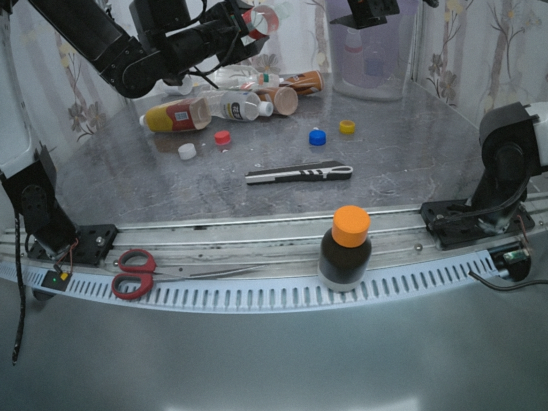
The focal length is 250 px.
**Question:** Need to know the nearer one: the spot at pixel (153,38) or the clear plastic bottle located at (219,101).
**Answer:** spot at pixel (153,38)

**Question:** Tell me the distance from the viewpoint to the spot at pixel (463,146). Give it in centimetres. No need to be exact. Number only.
**Answer:** 39

**Question:** Which is nearer to the camera, would you say: the spot at pixel (424,378) or the red handled scissors located at (223,270)?
**Answer:** spot at pixel (424,378)

**Question:** Need depth of the spot at pixel (84,392) from the camera. Give it in centimetres. No need to be exact. Number only.
**Answer:** 14

